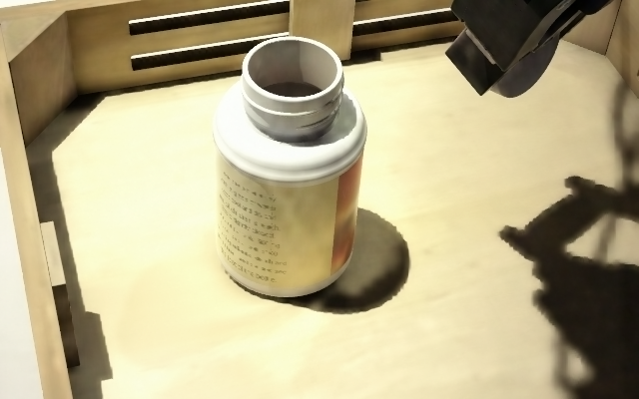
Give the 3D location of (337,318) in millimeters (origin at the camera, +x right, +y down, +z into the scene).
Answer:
(7, 46, 438)

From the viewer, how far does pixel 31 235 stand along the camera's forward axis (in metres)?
0.395

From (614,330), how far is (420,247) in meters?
0.083

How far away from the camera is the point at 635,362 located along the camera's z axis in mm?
431

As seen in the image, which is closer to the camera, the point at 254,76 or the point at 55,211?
the point at 254,76

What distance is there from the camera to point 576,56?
557 millimetres

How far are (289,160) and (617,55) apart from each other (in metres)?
0.227

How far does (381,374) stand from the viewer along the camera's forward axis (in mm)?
421

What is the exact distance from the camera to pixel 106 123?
507mm

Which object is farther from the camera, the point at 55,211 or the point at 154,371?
the point at 55,211

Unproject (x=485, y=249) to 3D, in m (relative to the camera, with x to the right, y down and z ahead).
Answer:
(0.068, 0.021, 0.466)

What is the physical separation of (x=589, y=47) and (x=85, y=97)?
24.5 cm

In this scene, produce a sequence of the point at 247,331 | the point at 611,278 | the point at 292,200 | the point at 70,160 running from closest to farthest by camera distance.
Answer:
the point at 292,200 < the point at 247,331 < the point at 611,278 < the point at 70,160

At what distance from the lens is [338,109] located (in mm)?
408

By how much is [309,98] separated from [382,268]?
0.101 metres

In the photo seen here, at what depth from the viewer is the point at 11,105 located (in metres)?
0.440

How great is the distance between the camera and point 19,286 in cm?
44.4
